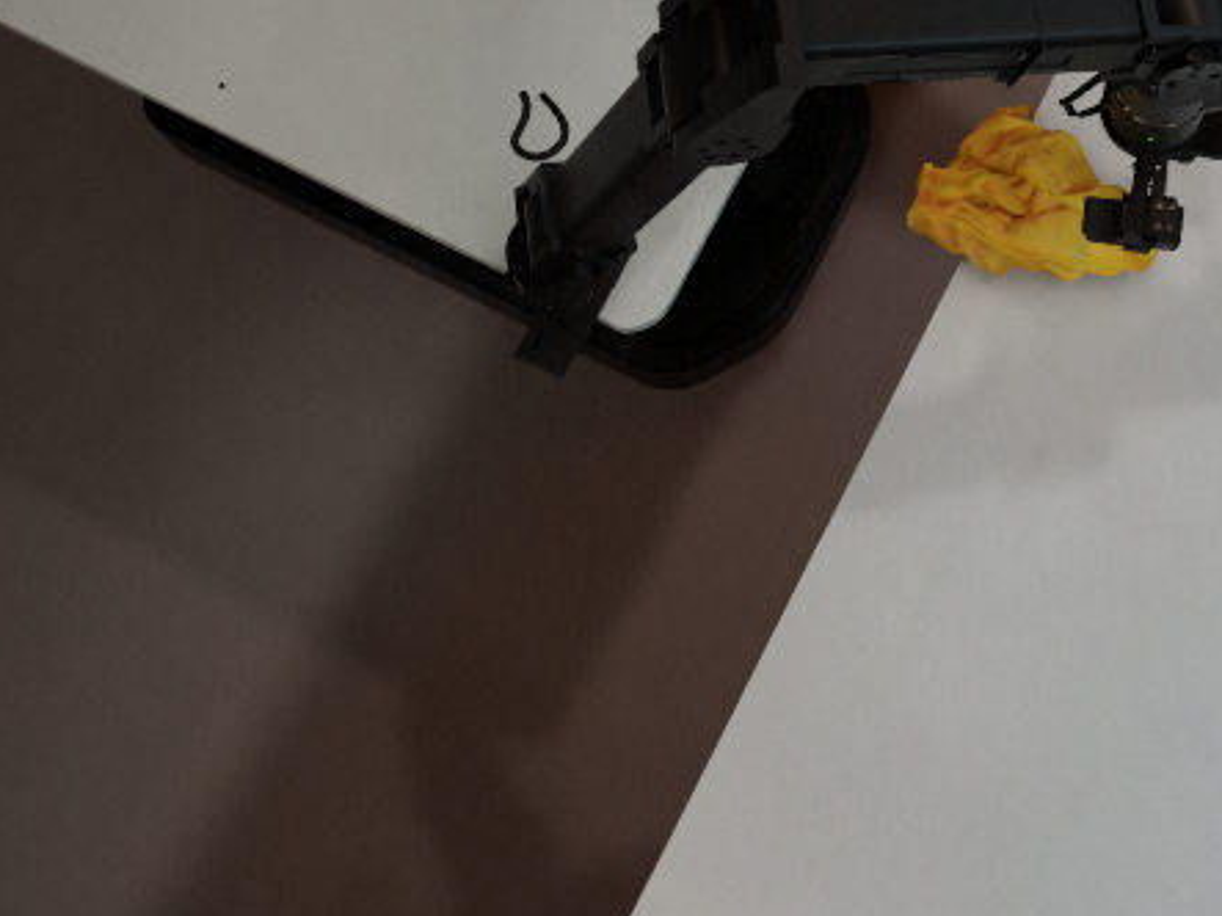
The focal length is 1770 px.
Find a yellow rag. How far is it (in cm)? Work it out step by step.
Pixel: (1038, 186)
Opposite edges: (957, 157), (1118, 273)
Size in the image = sqrt((1118 - 957)**2 + (273 - 157)**2) = 198 px
Real size ~ 14.4 cm
Distance from the camera = focal length * real size / size in the image = 1770 * 14.4 / 198 = 128.7 cm
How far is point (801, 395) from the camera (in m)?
2.019
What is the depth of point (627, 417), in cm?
201.7
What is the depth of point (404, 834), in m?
1.894
